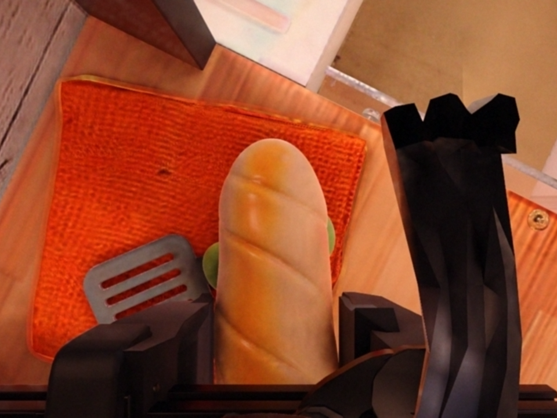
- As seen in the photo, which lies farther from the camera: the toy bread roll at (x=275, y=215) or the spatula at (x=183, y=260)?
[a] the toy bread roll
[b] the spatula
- [b]
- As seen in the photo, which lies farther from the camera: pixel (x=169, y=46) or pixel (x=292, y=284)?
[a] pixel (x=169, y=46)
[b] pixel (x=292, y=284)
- [a]
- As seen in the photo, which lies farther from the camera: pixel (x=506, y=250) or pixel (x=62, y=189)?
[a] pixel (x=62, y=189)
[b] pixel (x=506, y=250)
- [a]
